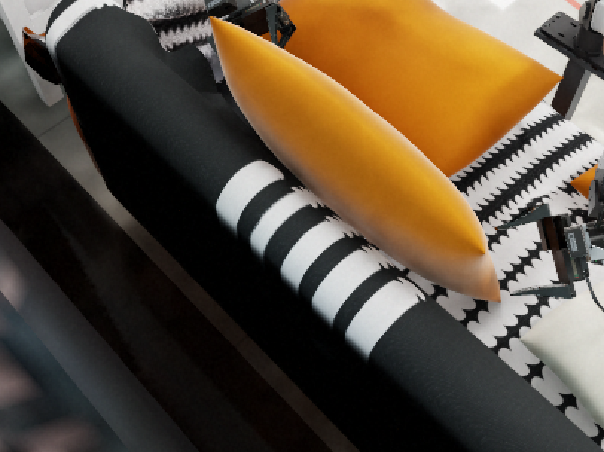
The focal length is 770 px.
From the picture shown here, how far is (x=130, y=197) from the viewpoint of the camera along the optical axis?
1581 mm

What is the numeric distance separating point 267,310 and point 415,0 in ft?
2.206

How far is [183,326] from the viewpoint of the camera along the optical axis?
1.731 m

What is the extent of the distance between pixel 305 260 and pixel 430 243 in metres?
0.173

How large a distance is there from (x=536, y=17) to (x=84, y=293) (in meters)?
1.452

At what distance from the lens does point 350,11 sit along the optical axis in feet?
4.792

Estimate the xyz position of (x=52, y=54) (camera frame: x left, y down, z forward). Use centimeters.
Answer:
(43.1, -29.7, 132.8)

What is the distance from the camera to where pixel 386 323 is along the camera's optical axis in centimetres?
100.3

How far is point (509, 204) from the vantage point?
141.1cm

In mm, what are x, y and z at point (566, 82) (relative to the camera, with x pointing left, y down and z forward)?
(-565, -307, 1652)

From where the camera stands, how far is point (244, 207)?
1109mm

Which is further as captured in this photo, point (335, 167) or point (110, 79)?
point (110, 79)

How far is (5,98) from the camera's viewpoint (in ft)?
6.827

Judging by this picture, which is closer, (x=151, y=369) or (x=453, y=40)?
(x=453, y=40)

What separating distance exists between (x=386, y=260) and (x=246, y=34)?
389 millimetres

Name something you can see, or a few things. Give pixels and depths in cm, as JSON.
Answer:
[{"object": "large orange cushion", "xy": [336, 156], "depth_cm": 105.4}]

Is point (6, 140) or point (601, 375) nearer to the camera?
point (601, 375)

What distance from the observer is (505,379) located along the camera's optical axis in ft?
3.178
